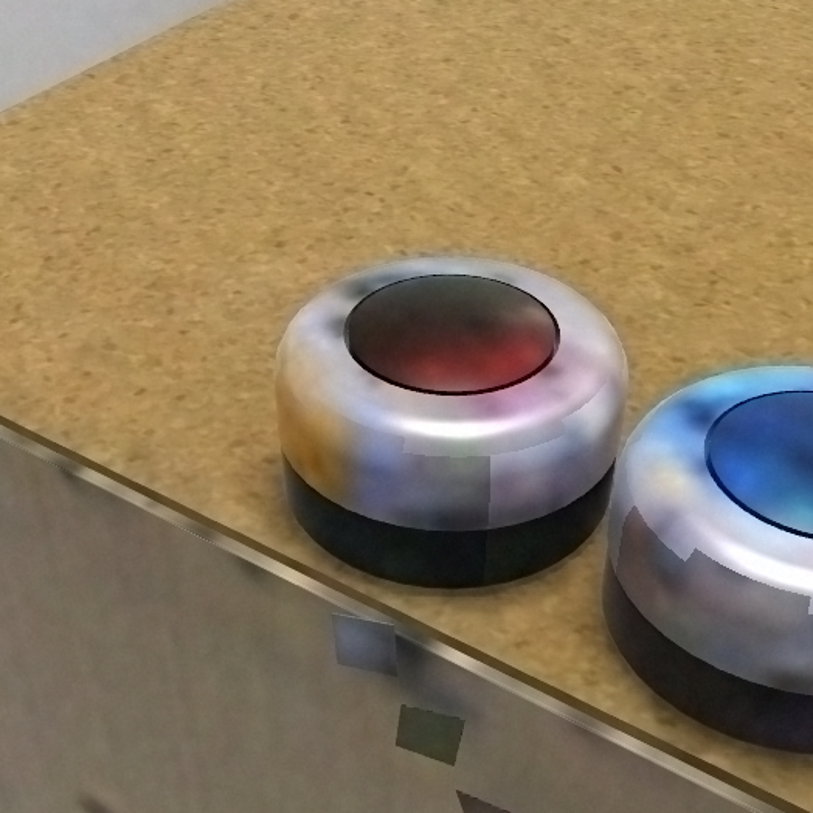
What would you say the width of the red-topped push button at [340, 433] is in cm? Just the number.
7
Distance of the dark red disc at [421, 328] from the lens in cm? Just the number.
27
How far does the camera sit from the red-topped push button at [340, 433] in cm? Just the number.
25
